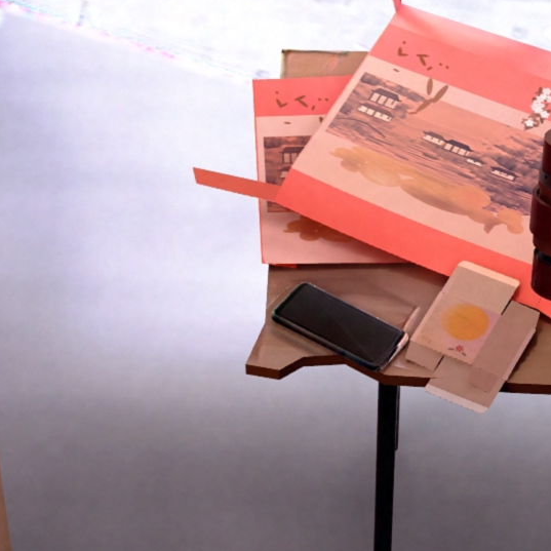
Question: What depth does the camera see the black phone at (x=307, y=302) at?
Answer: Roughly 9.6 ft.

Question: Determine the distance from the small beige box at (x=454, y=315) to the spot at (x=289, y=172).
Answer: Roughly 1.0 ft.

Question: Guess how far the small beige box at (x=454, y=315) is from the lens.
Answer: Roughly 9.5 ft.

Question: Please give distance of the spot at (x=368, y=60) from the black phone at (x=307, y=302).
Answer: Roughly 1.4 ft.

Question: What depth does the camera see the spot at (x=406, y=222) at?
Answer: Roughly 9.8 ft.

Question: Say the depth of the spot at (x=265, y=251).
Answer: Roughly 9.8 ft.

